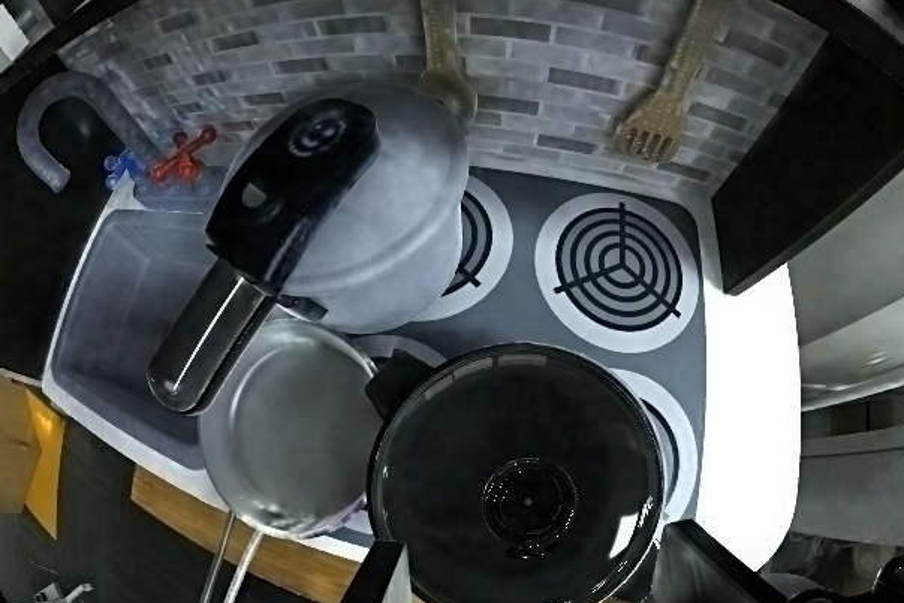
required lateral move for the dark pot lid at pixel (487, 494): left
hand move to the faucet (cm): left by 26.4, then up by 18.9, then forward by 10.0
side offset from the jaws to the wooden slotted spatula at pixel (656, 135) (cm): right by 9.8
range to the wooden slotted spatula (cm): 21.2
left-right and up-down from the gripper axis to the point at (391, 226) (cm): left by 4.8, then up by 9.7
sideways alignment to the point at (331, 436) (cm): left by 9.7
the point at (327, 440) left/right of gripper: left
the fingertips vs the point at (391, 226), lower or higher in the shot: lower
